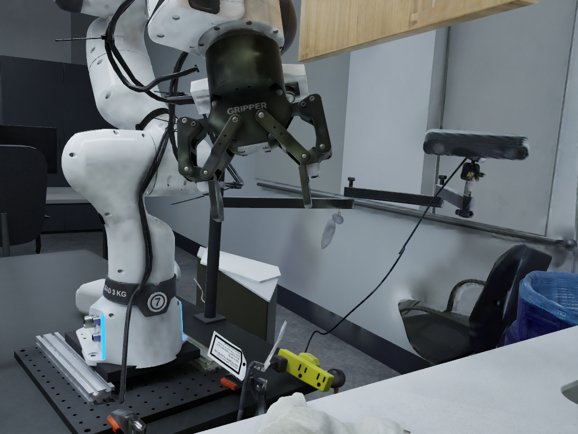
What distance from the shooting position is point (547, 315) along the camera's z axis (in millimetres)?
1475

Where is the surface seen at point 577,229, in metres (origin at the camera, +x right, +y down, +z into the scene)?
(1.118, 0.047, 1.987)

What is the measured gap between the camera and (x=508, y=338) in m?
1.643

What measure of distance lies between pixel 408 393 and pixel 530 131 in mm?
1683

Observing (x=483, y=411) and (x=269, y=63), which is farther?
(x=483, y=411)

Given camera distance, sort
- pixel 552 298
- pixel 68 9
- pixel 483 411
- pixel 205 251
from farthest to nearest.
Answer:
1. pixel 205 251
2. pixel 552 298
3. pixel 68 9
4. pixel 483 411

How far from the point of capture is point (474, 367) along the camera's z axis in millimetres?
891

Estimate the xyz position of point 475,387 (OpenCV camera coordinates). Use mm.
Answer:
(297, 271, 818)

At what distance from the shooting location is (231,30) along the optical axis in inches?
19.09

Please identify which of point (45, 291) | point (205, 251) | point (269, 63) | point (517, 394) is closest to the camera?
point (269, 63)

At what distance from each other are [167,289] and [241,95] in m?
0.477

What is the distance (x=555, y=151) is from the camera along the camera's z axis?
2035 millimetres

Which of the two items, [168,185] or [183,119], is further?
[168,185]

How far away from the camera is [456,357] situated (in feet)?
6.297

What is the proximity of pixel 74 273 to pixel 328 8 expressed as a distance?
1.165 m

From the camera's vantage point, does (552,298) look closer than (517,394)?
No

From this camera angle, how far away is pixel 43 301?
1.275 m

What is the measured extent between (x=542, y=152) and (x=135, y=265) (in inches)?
71.43

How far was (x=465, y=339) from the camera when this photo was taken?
2069 millimetres

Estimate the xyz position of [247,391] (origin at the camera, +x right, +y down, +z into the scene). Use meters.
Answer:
(-0.072, 0.300, 0.886)

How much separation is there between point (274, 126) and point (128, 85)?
168 mm

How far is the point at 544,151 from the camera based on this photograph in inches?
81.54

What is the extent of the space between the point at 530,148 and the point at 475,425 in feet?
5.568
